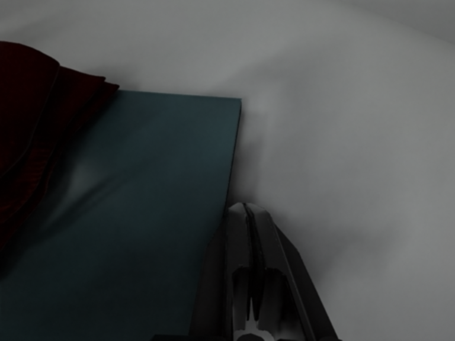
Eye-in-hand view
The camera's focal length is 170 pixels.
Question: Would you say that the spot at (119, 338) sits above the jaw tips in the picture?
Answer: no

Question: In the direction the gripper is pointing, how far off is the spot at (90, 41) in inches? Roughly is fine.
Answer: 5

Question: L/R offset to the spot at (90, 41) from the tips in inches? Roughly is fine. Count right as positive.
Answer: -6

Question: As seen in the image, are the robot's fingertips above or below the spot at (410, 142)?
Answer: below

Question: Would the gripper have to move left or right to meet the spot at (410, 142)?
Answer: right

